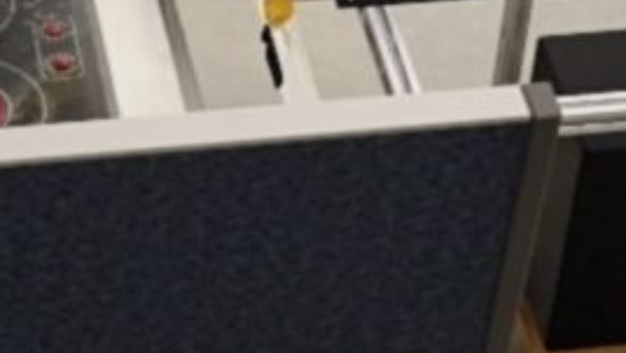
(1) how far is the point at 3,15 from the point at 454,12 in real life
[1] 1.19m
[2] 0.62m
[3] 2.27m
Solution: [1]
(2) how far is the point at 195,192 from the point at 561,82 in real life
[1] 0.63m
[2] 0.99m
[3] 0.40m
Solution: [2]
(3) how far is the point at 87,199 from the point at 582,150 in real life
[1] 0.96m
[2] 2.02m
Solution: [1]
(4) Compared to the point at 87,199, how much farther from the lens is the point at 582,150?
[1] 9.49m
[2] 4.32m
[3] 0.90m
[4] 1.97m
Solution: [3]
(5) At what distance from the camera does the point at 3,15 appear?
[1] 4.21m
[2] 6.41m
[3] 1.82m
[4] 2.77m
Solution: [3]
